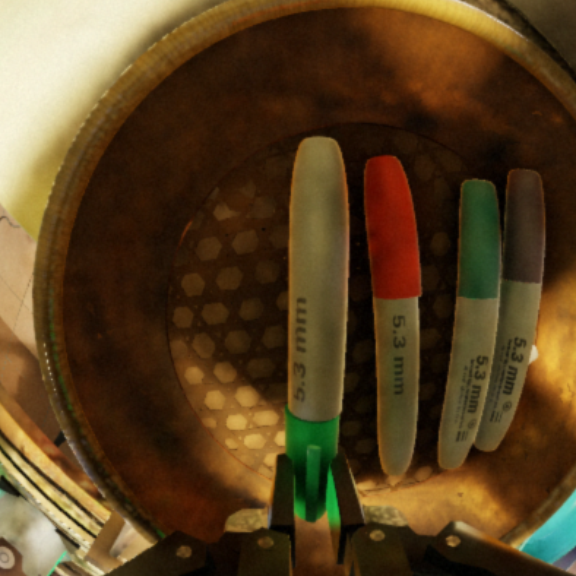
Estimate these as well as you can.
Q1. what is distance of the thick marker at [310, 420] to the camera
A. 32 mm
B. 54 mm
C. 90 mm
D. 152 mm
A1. C

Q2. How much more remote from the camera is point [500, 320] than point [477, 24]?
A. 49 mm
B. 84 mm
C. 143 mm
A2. A

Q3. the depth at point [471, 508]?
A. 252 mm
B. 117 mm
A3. B

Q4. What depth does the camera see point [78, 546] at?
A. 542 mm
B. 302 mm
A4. B

